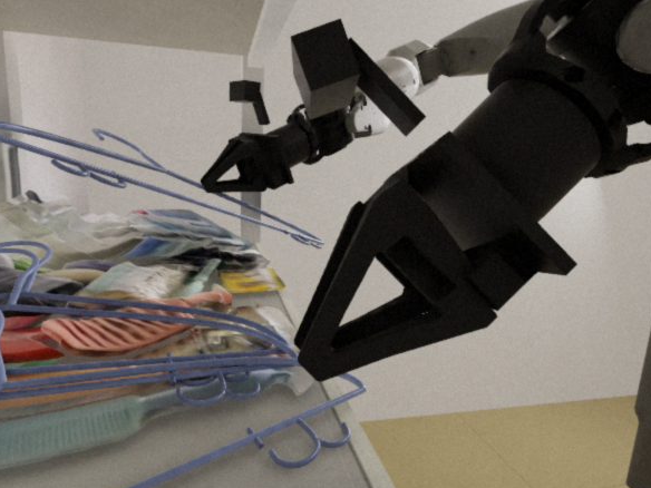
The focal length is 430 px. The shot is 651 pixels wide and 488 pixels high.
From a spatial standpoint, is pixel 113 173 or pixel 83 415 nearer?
pixel 83 415

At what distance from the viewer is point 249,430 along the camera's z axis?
0.26 metres

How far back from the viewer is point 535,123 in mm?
176

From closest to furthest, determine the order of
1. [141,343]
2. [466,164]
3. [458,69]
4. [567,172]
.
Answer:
1. [466,164]
2. [567,172]
3. [141,343]
4. [458,69]

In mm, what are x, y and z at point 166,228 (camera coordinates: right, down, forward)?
(-268, -25, 721)

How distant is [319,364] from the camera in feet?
0.60

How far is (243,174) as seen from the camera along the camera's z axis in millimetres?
588

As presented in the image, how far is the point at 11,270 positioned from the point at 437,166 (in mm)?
467

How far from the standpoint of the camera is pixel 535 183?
176 millimetres

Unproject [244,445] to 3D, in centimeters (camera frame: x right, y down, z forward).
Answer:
(-4.8, 12.0, 25.3)

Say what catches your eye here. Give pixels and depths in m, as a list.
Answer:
- blue hanger (236, 446): 0.250 m

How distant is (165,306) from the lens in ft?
1.28

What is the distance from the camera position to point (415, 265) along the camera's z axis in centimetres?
17.7

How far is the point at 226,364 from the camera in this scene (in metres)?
0.32

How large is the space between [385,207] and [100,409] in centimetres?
23.7

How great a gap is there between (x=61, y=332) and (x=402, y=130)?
297 millimetres

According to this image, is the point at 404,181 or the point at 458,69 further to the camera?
the point at 458,69

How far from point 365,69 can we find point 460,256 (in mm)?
92
